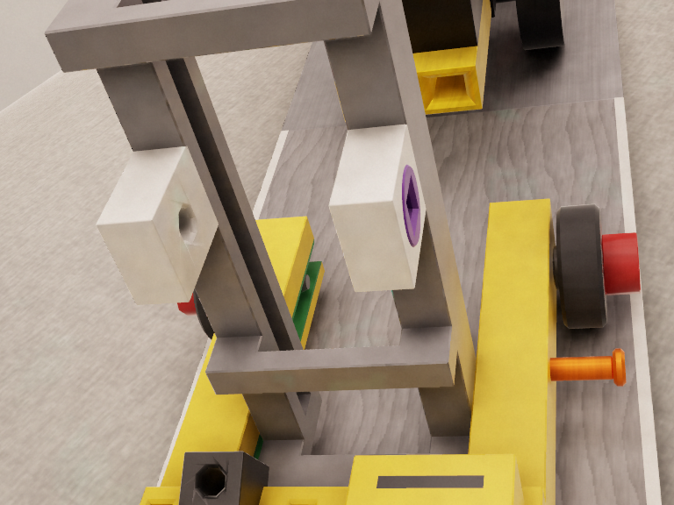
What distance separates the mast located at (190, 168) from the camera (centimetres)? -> 16.6 cm
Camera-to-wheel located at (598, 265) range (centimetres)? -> 22.3 cm
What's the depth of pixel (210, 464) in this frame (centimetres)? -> 18.3 cm
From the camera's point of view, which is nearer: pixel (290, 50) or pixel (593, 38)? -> pixel (593, 38)
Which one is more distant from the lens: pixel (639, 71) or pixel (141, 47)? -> pixel (639, 71)
